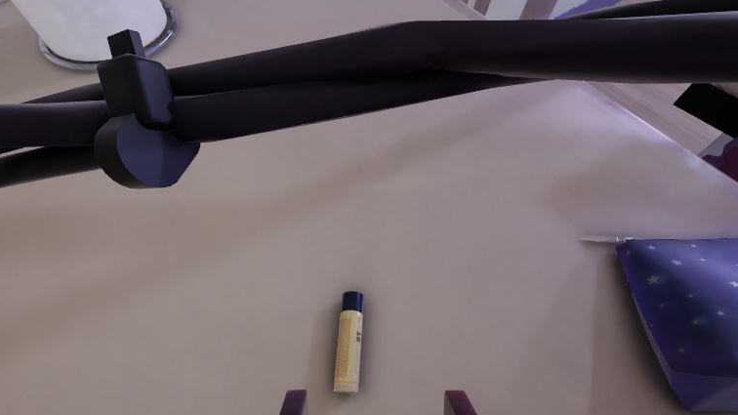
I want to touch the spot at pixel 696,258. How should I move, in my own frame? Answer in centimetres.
Move 24.6cm to the right, 3.8cm up and 13.9cm forward.

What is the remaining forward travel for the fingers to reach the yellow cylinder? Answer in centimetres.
Approx. 10.8cm.

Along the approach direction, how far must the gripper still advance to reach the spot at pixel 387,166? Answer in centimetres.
Still 22.0cm.

